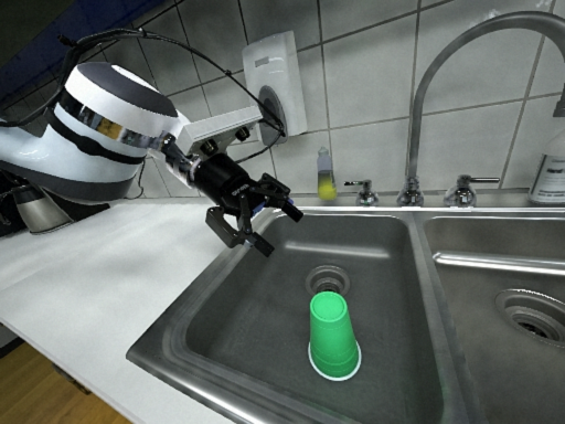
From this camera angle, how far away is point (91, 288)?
46.4 centimetres

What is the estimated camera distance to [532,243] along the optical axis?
0.42m

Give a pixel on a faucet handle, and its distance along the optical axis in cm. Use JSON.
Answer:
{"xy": [462, 179], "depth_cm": 45.0}

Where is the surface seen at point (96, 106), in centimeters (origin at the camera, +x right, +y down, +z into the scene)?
(-20.1, -11.4, 21.9)

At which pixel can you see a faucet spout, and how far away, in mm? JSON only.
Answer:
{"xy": [526, 21], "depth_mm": 271}

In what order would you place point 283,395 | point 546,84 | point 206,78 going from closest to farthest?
point 283,395 < point 546,84 < point 206,78

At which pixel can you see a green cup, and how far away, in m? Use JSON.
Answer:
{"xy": [333, 362], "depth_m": 0.320}

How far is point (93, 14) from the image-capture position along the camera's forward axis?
0.59m

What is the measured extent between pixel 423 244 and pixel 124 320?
569mm

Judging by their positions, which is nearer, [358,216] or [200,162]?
[200,162]

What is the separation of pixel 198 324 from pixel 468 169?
705 mm

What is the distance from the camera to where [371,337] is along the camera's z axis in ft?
1.24

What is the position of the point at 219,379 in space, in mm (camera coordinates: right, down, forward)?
(-78, 206, 251)

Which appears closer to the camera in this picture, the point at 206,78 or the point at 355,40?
the point at 355,40

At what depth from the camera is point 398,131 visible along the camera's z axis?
20.84 inches

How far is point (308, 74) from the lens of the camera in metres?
0.55

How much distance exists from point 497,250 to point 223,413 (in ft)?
1.96

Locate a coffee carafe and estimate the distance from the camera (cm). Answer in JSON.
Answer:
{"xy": [36, 218], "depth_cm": 87.3}

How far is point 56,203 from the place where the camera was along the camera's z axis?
88.6 cm

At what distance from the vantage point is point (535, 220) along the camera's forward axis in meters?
0.40

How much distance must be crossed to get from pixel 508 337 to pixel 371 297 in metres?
0.21
